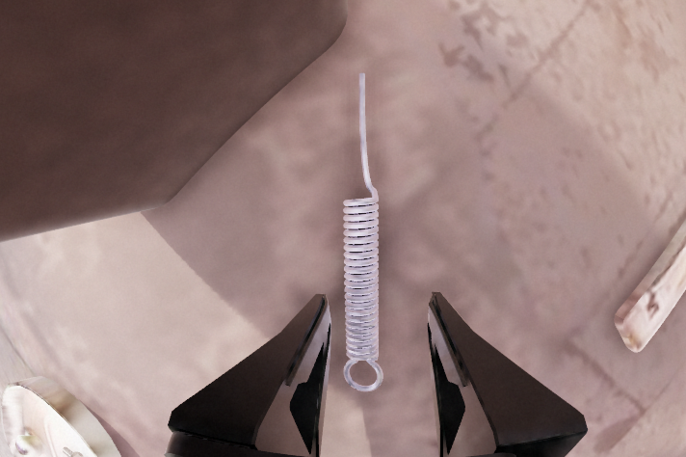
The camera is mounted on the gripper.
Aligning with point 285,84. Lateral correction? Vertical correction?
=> 3.8 centimeters left and 7.9 centimeters up
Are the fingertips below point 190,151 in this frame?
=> yes
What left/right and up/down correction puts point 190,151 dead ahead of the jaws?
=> 6.7 centimeters left and 6.3 centimeters up
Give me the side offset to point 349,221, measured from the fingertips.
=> 1.1 centimeters left
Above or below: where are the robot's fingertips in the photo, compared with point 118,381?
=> above
